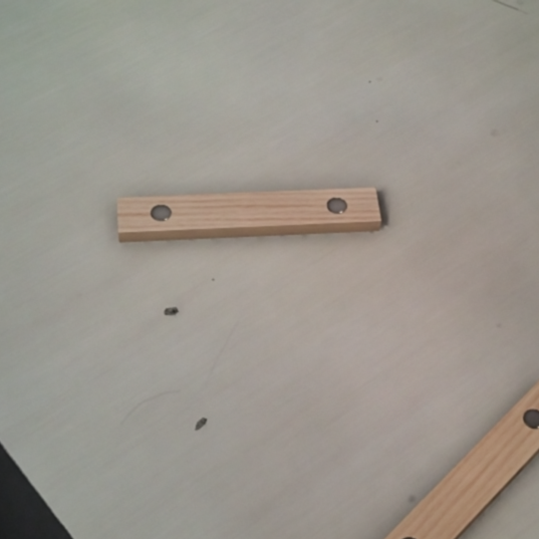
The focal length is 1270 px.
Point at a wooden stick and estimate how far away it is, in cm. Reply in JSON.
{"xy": [232, 219], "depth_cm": 50.9}
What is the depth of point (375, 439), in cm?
46.7
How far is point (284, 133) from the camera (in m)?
0.55
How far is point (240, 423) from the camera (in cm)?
46.6
